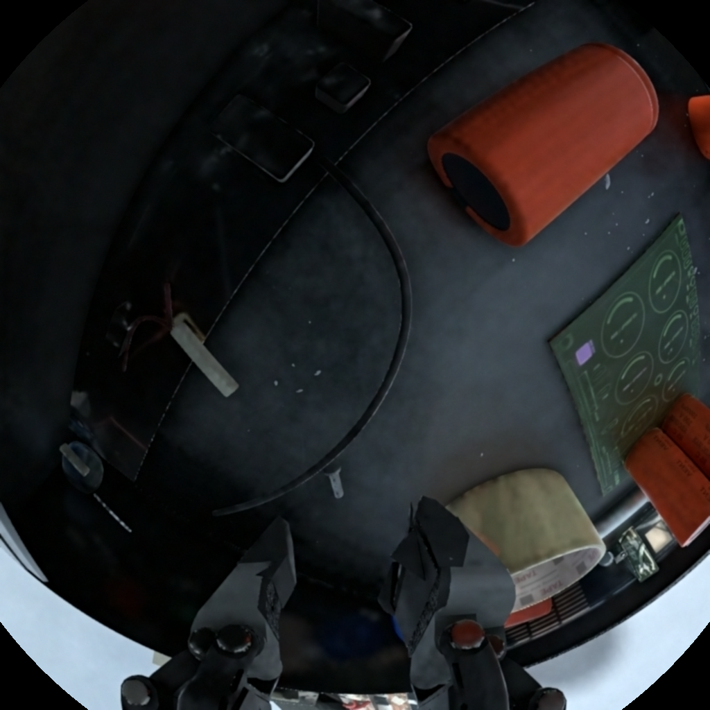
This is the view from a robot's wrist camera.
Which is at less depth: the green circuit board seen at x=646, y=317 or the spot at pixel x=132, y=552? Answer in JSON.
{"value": "green circuit board seen at x=646, y=317"}
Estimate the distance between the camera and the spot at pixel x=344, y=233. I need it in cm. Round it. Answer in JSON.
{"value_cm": 9}
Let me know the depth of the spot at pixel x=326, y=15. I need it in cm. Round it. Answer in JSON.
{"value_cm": 4}
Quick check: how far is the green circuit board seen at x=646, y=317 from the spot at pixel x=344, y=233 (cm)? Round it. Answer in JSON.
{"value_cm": 14}
